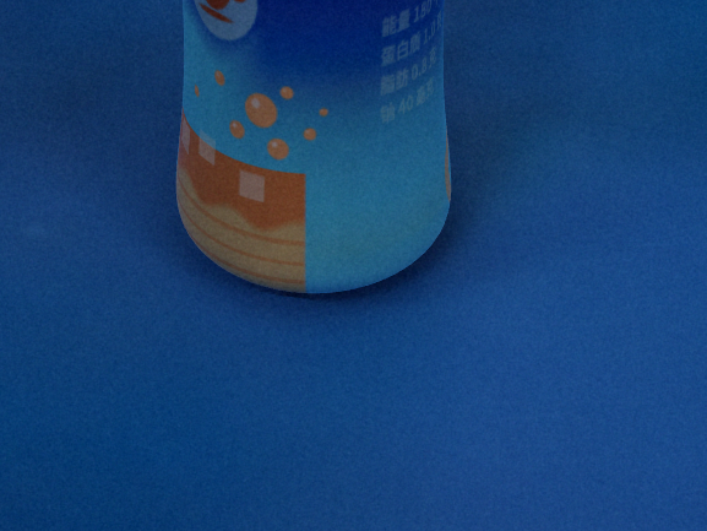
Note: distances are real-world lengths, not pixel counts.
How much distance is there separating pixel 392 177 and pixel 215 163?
3.7cm

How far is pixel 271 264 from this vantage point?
1.015ft

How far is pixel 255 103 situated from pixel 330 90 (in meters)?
0.02

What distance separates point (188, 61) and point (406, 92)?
0.150 ft

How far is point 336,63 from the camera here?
0.28 meters

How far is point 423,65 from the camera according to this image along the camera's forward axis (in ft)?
0.97

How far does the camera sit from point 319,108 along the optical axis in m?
0.29

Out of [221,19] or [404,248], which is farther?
[404,248]

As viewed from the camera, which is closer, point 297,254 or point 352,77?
point 352,77

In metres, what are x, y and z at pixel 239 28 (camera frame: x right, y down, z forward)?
(-0.022, -0.045, 0.281)

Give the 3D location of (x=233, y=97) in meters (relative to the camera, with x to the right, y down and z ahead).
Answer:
(-0.024, -0.033, 0.292)

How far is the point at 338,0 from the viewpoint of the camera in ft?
0.90

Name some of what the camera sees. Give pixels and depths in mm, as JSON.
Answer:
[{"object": "blue drink bottle", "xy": [335, 7], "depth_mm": 275}]

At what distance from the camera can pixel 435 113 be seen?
30.8 centimetres

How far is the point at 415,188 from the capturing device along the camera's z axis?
309 millimetres

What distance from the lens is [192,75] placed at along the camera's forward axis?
0.30 metres

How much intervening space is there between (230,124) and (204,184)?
0.02 meters
